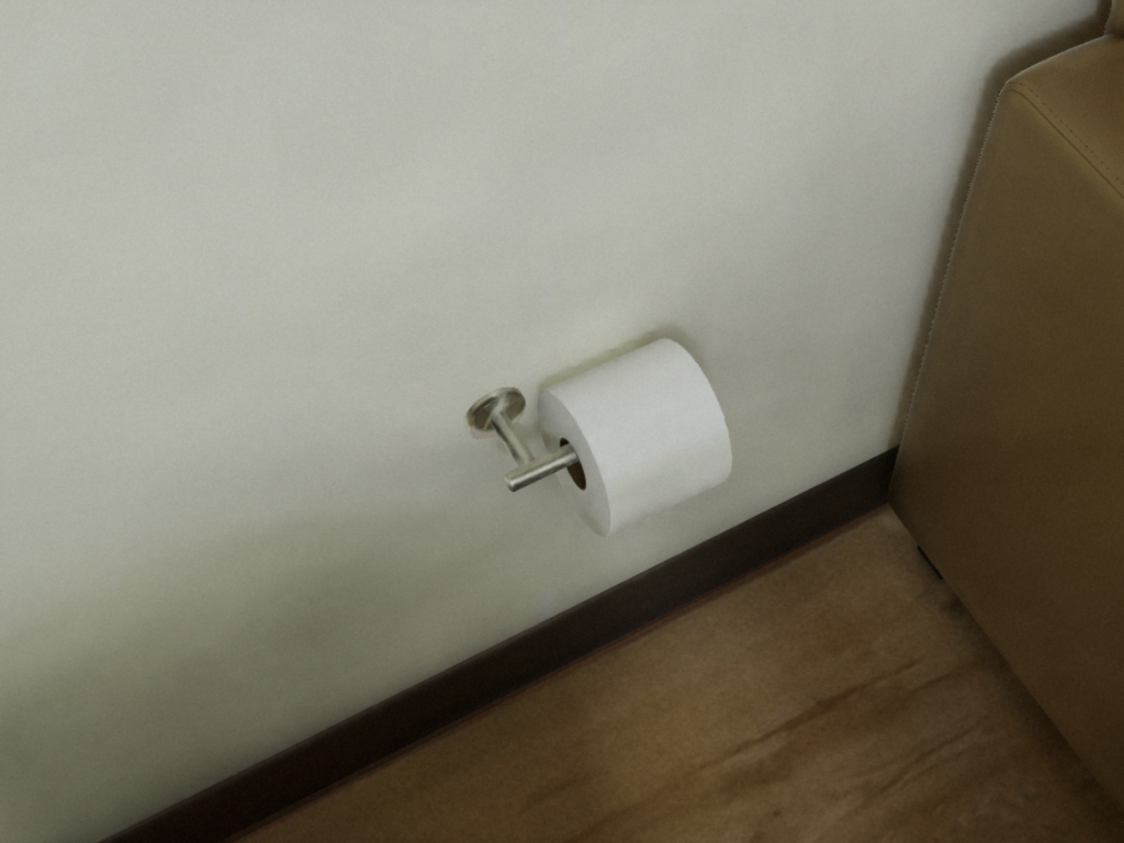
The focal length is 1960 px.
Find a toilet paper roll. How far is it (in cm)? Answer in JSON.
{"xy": [666, 429], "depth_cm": 141.4}
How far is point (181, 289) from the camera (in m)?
1.179
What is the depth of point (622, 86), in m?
1.249
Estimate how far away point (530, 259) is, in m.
1.344
